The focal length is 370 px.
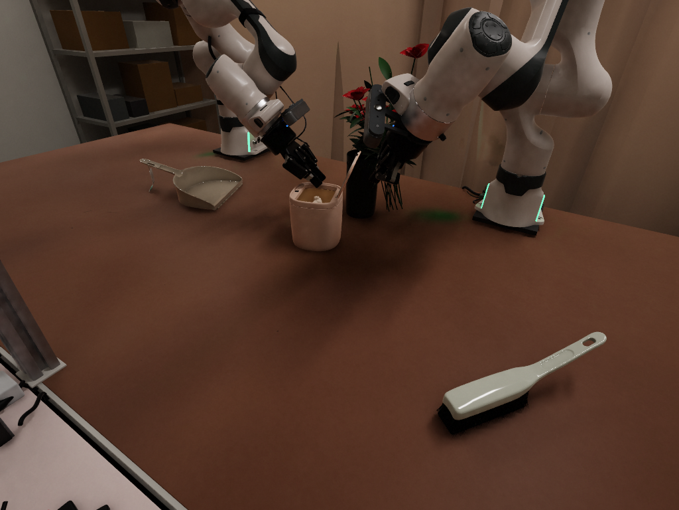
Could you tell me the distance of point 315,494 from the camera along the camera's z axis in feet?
1.481

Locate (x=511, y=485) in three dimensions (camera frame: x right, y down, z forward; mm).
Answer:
(217, 291, 465)

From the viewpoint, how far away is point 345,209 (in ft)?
3.653

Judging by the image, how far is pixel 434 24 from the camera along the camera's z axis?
2.178 metres

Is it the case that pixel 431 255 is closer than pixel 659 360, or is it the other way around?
pixel 659 360

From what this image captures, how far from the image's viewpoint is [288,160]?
86.4 cm

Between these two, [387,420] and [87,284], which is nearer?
[387,420]

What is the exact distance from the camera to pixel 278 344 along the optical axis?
65.3 centimetres

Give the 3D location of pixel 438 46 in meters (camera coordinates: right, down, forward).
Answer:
(0.152, -0.319, 0.563)

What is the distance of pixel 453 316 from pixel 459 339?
0.062 m

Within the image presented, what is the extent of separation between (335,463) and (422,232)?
0.661 metres

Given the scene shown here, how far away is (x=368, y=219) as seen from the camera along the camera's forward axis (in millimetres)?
1063

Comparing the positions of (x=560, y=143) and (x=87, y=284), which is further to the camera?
(x=560, y=143)

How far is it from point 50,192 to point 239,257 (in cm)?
75.9

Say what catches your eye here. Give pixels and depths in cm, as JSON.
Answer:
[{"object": "small bin", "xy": [306, 226], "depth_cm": 87.7}, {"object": "dustpan", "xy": [211, 192], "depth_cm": 118.4}, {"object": "white brush", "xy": [472, 409], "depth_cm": 49.7}]

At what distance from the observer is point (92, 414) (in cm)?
53.3

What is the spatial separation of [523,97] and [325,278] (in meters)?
0.503

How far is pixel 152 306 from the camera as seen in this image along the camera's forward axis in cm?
73.0
